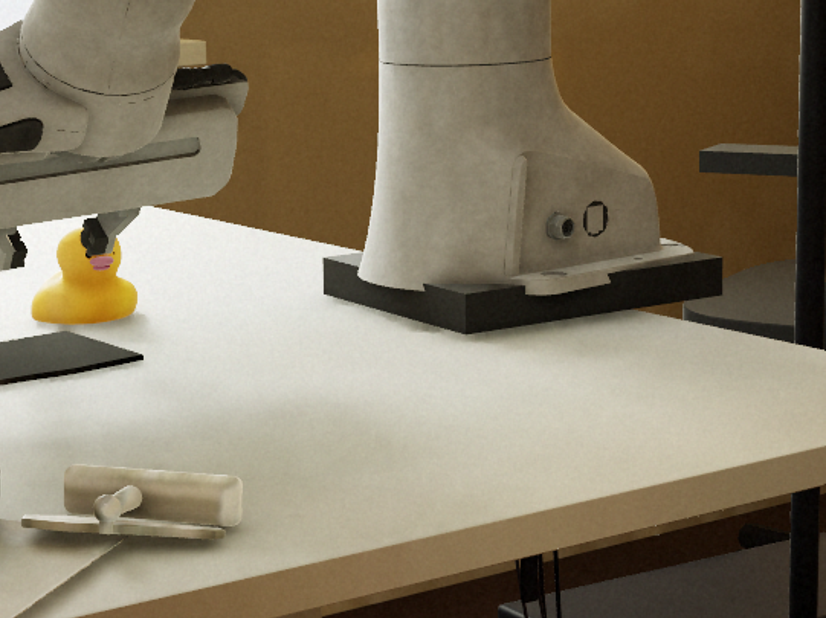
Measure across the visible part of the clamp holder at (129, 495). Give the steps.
Actual size ~ 8.0 cm
Edge pixels: (64, 497), (241, 507)
Size in the image = sqrt((241 - 64)**2 + (507 - 497)**2) = 177 px
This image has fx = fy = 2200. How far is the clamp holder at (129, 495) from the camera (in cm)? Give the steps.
Distance = focal length * actual size / size in the image = 2200 * 8.0 / 177 = 99.4 cm
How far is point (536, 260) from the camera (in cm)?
138.4
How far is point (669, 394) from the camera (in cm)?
118.7
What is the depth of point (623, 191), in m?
1.424
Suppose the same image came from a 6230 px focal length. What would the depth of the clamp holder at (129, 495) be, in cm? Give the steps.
Distance = focal length * actual size / size in the image = 6230 * 8.0 / 177 = 281.6 cm
